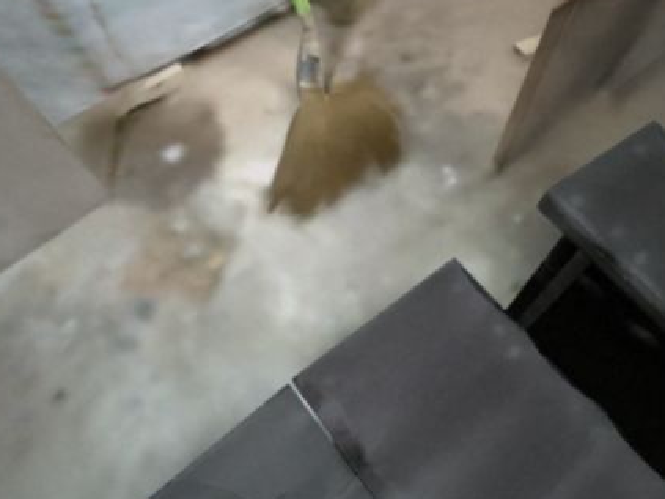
What depth would a depth sensor at the camera report for the spot at pixel [371, 145] (centimetres)?
Answer: 86.6 centimeters.
If I drew a straight line from the broom at [332, 128] to the spot at pixel [261, 477], how long would it be (centimetres)?
Answer: 69.4 centimeters.
Give the 3D distance separating the spot at pixel [661, 148] and the spot at pixel [371, 145]. Answer in centimetres.
Answer: 54.4 centimeters.
What's farther from the viewpoint: the broom at [332, 128] or the spot at pixel [661, 148]?
Answer: The broom at [332, 128].
What distance separates the spot at pixel [35, 161] from the camera (centimetres)?
Answer: 72.9 centimeters.
Depth of the spot at pixel [527, 471] from the viewer (centimetres)?
Answer: 25.7 centimeters.
Length of the straight line joining the spot at pixel [3, 181] and the spot at pixel [527, 471] (centimetres)?
Answer: 78.7 centimeters.
